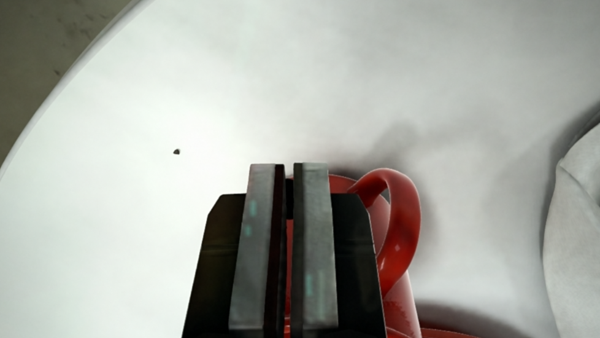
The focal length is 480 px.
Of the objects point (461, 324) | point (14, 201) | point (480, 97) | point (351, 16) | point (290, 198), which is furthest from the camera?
point (461, 324)

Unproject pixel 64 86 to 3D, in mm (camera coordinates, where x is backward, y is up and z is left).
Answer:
(-192, 33, 94)

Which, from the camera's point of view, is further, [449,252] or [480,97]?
[449,252]

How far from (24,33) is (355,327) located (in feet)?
3.611

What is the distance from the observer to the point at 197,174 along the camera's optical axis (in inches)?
8.73

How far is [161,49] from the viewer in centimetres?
18.1

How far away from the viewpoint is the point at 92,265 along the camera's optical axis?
267mm

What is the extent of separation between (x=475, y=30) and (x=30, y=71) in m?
1.072

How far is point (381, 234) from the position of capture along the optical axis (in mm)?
200

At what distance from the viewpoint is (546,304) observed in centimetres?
28.3

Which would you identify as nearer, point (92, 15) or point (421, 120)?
point (421, 120)

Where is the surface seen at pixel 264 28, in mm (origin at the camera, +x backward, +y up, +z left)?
(-175, 51, 13)

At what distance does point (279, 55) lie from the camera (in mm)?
182

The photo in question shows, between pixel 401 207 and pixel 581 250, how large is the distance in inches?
3.60

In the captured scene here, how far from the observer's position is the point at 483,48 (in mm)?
178

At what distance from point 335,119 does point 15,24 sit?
988 millimetres

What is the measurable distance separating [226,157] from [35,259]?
134 mm

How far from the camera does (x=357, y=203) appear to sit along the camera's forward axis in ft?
0.282

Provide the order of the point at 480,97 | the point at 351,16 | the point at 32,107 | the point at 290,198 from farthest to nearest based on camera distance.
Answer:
the point at 32,107, the point at 480,97, the point at 351,16, the point at 290,198

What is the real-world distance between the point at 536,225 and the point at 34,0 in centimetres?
99.1

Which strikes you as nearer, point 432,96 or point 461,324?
point 432,96

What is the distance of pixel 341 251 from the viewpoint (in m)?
0.078

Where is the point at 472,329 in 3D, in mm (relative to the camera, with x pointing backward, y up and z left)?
(-302, -101, -108)
